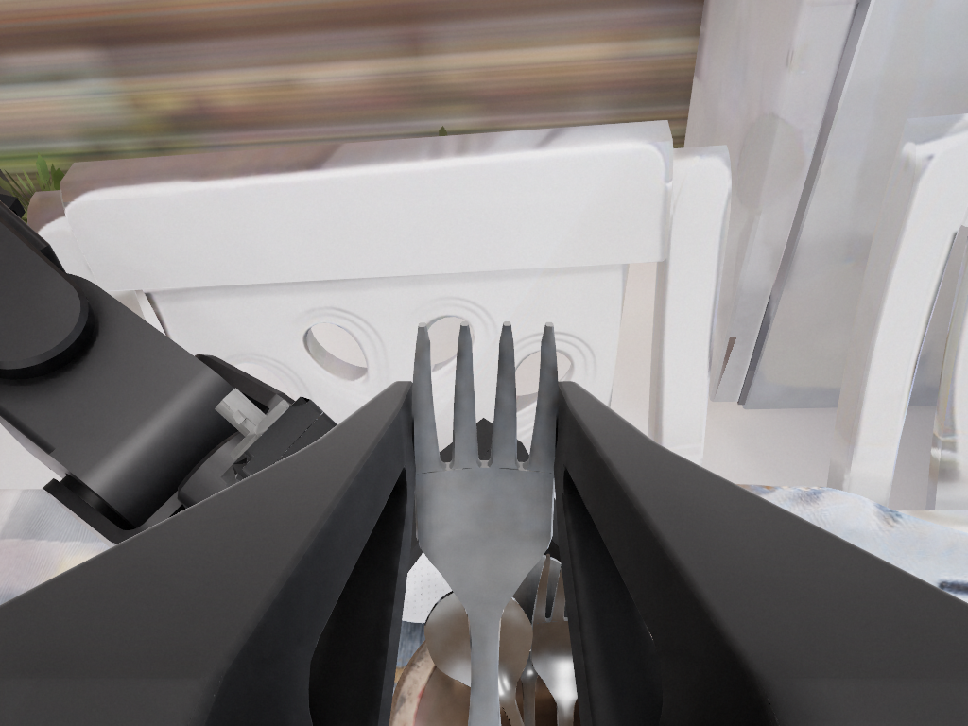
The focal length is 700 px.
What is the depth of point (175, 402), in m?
0.26
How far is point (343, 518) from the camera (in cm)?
6.5
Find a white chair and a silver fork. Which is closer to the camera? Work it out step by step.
White chair: at (873, 435), depth: about 44.3 cm
Silver fork: at (462, 499), depth: about 12.2 cm
Depths: 12.2 < 44.3
Closer: silver fork
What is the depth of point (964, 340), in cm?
41.9
